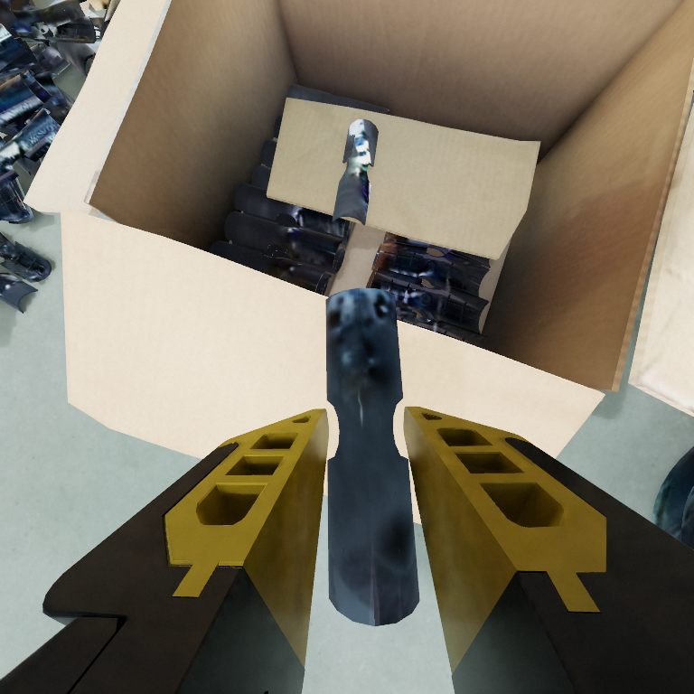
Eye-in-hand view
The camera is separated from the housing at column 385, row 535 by 3.1 inches.
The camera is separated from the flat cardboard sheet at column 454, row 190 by 9.3 inches.
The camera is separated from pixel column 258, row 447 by 2.6 inches.
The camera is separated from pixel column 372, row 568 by 3.0 inches.
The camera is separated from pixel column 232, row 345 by 5.6 inches.
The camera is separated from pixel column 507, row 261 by 10.2 inches.
